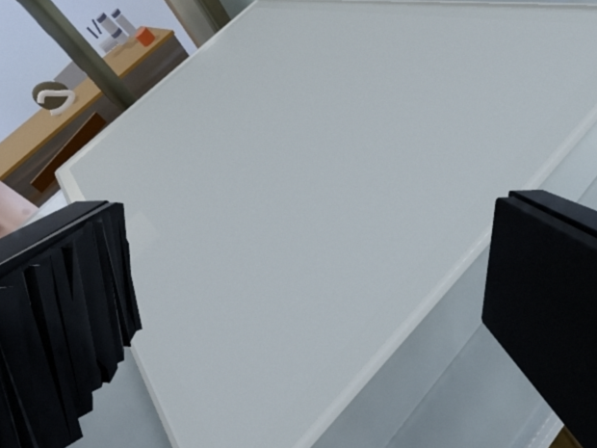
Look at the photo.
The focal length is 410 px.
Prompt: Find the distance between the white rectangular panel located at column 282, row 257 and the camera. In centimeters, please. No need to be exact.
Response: 21 centimeters, roughly.

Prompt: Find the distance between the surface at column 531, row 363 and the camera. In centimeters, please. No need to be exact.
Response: 7 centimeters, roughly.

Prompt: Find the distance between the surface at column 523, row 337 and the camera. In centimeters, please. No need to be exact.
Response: 7 centimeters, roughly.

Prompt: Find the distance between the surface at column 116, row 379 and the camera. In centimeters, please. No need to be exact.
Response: 22 centimeters, roughly.

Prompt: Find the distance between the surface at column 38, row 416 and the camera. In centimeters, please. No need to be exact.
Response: 5 centimeters, roughly.

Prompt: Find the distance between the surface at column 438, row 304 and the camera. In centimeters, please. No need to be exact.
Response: 16 centimeters, roughly.

